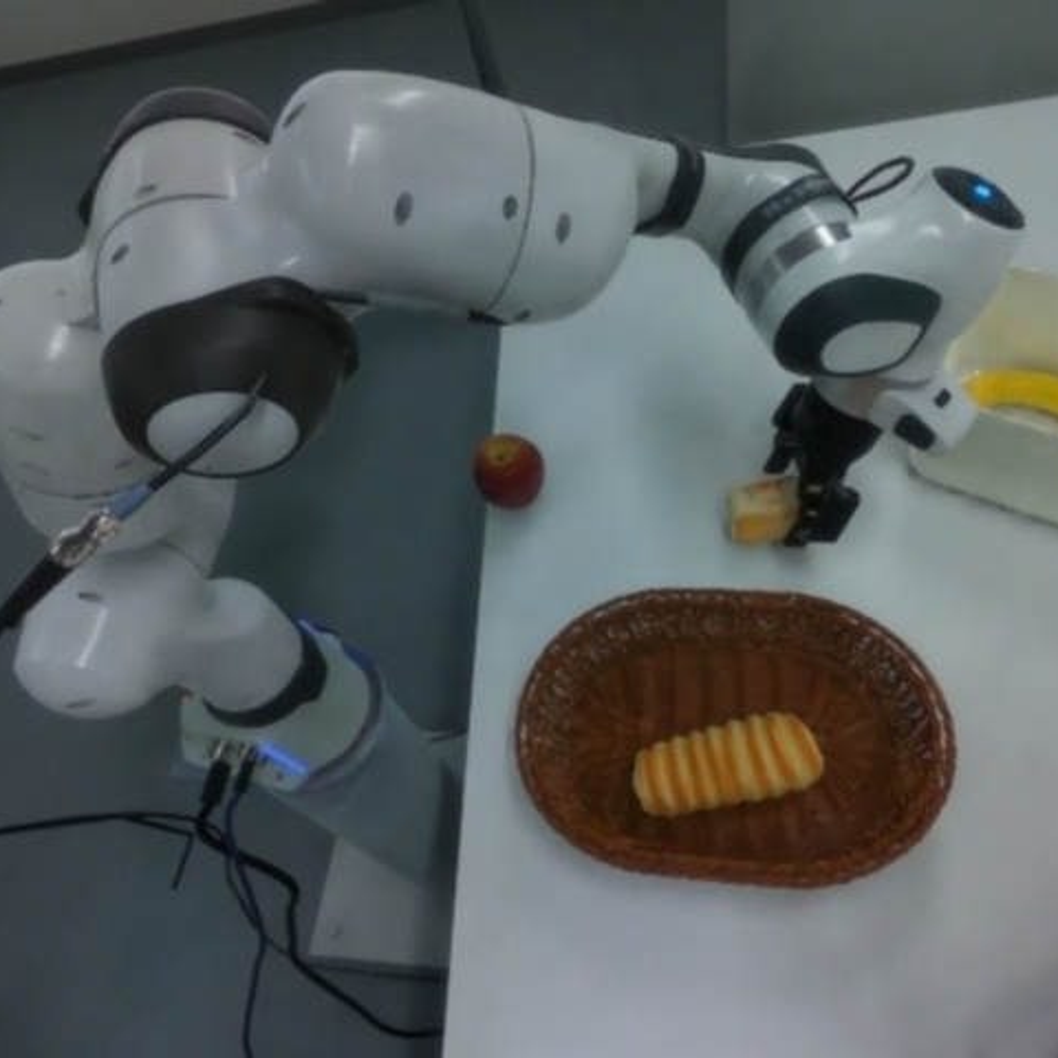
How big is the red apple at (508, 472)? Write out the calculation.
True size ~ 8.1 cm
Edges: (508, 434), (508, 510)
Size in the image = 510 - 434 = 76 px
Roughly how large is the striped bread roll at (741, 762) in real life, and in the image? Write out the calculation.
True size ~ 15.0 cm
Edges: (637, 791), (815, 742)
Size in the image = sqrt((815 - 637)**2 + (791 - 742)**2) = 185 px
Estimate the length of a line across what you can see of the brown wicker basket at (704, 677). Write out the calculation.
True size ~ 34.6 cm
Edges: (516, 718), (956, 753)
Size in the image = sqrt((956 - 516)**2 + (753 - 718)**2) = 441 px
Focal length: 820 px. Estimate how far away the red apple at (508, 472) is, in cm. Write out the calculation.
Depth = focal length * true size / size in the image = 820 * 8.1 / 76 = 87.4 cm
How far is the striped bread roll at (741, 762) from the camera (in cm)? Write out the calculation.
Depth = focal length * true size / size in the image = 820 * 15.0 / 185 = 66.5 cm
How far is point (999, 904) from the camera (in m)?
0.620
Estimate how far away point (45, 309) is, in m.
0.417
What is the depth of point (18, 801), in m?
1.691
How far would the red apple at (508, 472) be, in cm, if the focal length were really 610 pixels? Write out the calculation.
Depth = focal length * true size / size in the image = 610 * 8.1 / 76 = 65.0 cm
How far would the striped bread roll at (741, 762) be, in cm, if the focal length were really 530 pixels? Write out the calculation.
Depth = focal length * true size / size in the image = 530 * 15.0 / 185 = 43.0 cm
